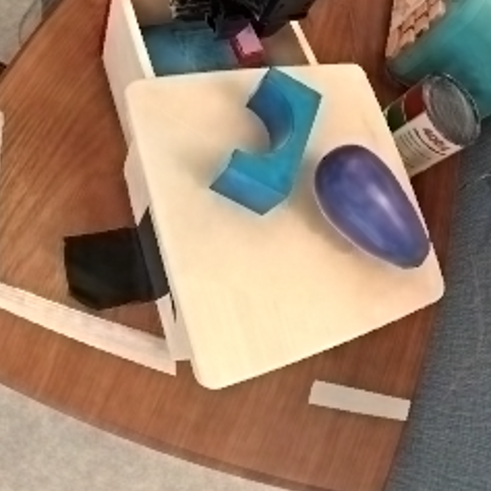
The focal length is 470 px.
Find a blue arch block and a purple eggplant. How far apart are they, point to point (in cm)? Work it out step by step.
Blue arch block: pixel (282, 106), depth ≈ 21.5 cm
Purple eggplant: pixel (351, 181), depth ≈ 19.7 cm
Difference in the image plane ≈ 4.5 cm
Depth difference = 21.5 - 19.7 = 1.8 cm
Straight-line distance = sqrt(difference in the image plane^2 + depth difference^2) = sqrt(4.5^2 + 1.8^2) = 4.8 cm
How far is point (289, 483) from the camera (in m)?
0.280
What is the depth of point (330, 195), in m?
0.203
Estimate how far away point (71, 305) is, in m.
0.280
